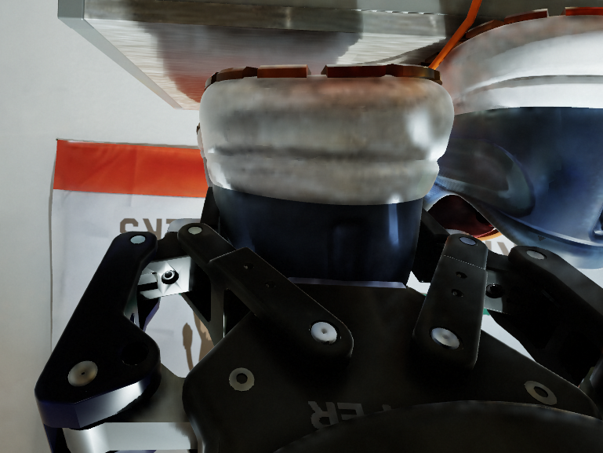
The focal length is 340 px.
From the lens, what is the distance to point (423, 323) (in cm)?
8.7

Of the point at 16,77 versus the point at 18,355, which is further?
the point at 18,355

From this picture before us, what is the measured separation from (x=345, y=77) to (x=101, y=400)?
100mm

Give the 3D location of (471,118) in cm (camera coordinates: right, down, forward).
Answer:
(8.2, -5.8, 19.0)

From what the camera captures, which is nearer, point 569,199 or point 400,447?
point 400,447

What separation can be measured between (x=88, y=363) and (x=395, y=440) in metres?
0.057

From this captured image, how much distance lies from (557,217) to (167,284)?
164 millimetres

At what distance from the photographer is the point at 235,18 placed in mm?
164

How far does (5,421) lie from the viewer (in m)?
0.840

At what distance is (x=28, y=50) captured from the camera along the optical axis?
2.229ft

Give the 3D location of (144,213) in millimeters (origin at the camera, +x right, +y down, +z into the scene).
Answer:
(-389, -36, 767)

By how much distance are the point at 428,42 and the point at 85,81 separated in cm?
84.3

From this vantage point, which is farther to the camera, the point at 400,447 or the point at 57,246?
the point at 57,246

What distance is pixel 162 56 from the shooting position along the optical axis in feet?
0.694

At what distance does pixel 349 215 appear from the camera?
0.363ft

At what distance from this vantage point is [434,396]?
0.080 m

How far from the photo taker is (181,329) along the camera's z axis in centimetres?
84.6

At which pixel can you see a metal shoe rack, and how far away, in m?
(167,21), 0.158 m
